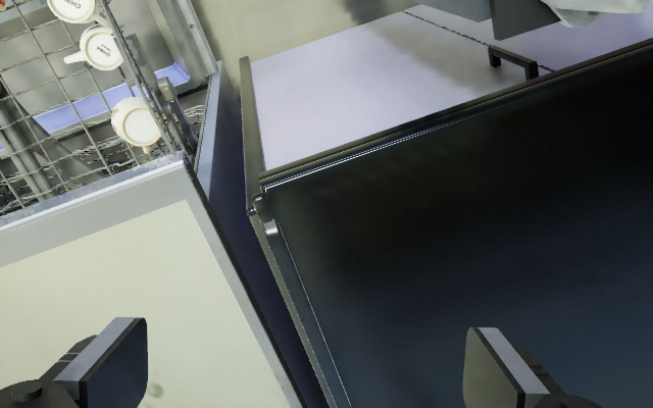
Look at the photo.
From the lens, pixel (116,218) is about five hundred forty-six millimetres away.
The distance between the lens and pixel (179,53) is one thousand one hundred fourteen millimetres.
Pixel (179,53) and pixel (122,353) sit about one thousand seventy-six millimetres from each other.
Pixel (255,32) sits one thousand two hundred ninety-two millimetres from the camera.
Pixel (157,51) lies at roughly one thousand one hundred twenty-five millimetres from the camera.
